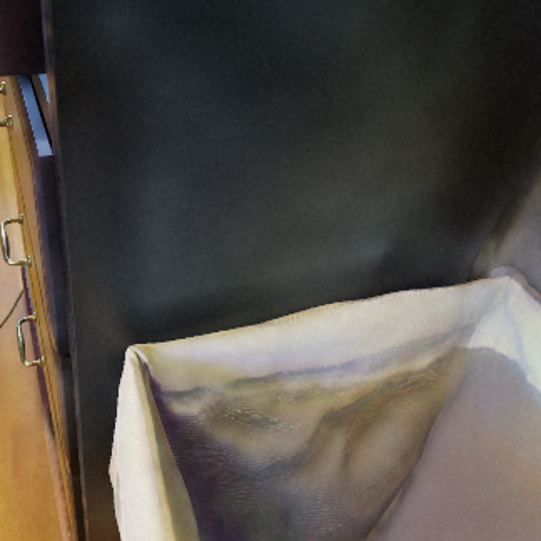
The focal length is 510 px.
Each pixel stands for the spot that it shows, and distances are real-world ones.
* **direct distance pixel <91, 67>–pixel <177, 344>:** 26.5 cm
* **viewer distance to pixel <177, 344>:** 45.8 cm
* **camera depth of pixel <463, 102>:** 43.1 cm
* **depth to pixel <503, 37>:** 40.2 cm
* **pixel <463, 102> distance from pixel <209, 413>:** 35.6 cm
